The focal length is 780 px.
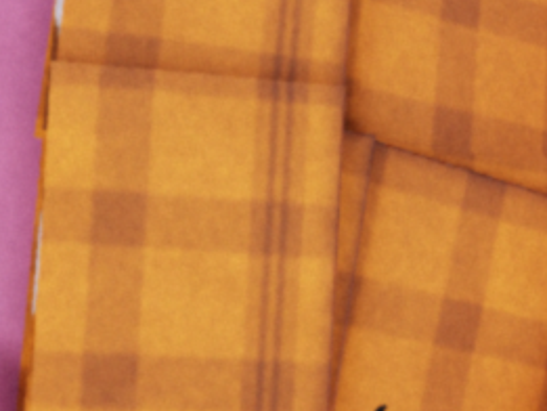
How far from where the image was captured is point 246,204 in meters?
0.201

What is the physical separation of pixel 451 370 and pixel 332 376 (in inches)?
1.57

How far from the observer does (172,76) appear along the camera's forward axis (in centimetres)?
20.3

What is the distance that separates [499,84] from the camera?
0.243 m

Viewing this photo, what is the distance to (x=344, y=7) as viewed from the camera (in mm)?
217

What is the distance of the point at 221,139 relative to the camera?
202 millimetres

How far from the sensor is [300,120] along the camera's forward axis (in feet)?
0.674

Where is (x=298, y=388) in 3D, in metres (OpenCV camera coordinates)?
(0.006, 0.047, 0.199)

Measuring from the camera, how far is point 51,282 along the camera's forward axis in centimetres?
19.2

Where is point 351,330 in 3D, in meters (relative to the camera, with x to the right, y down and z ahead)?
(0.021, 0.034, 0.213)

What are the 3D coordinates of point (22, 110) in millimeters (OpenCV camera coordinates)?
(-73, -27, 226)

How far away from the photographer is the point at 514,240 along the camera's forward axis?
0.233 metres

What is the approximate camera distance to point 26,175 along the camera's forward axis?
224mm
